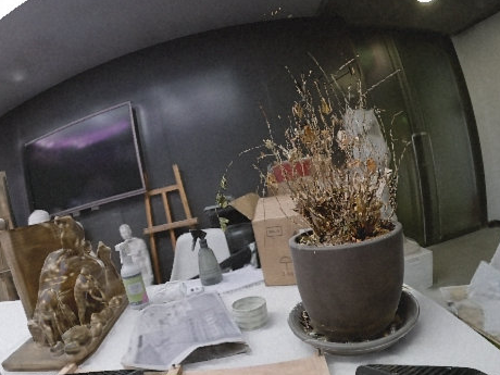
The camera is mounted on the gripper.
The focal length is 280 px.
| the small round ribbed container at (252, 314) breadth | 3.1 inches |
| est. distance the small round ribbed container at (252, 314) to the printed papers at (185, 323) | 7.7 inches |
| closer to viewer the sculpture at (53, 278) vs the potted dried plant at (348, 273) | the potted dried plant |
